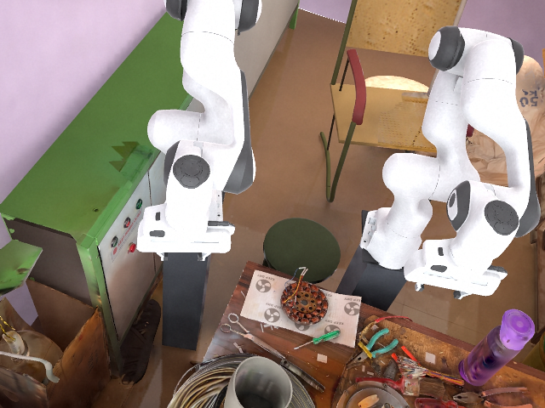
Q1. How far into the scene is the purple water bottle at (x=484, y=353), counting from the camera? Tell me briefly.
A1. About 1.29 m from the camera.

Q2. What does the copper wound stator measure across? Tell me briefly.
A2. About 0.13 m, judging by the image.

Q3. Compare the depth of the white cardboard sheet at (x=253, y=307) and the grey cylindrical vessel. Which is farther? Answer in a sentence.
A3. The white cardboard sheet is the farther one.

